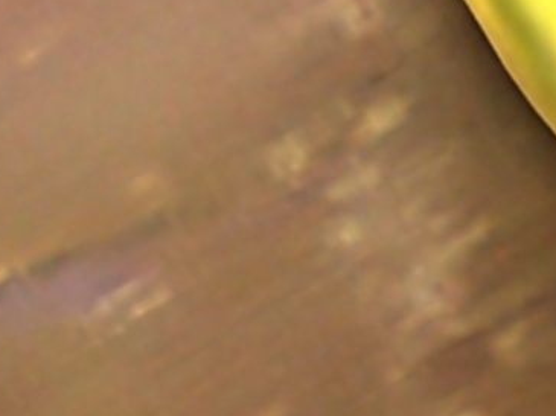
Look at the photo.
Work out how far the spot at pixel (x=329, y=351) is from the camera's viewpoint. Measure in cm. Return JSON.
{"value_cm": 24.7}
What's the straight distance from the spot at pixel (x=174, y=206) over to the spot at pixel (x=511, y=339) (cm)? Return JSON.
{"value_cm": 6.3}
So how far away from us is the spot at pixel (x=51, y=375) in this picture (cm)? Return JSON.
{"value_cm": 24.7}
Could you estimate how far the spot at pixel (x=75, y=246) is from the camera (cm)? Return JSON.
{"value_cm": 24.0}
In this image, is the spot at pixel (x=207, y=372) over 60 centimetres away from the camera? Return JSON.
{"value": false}
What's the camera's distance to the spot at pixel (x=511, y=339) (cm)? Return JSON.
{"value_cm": 24.7}
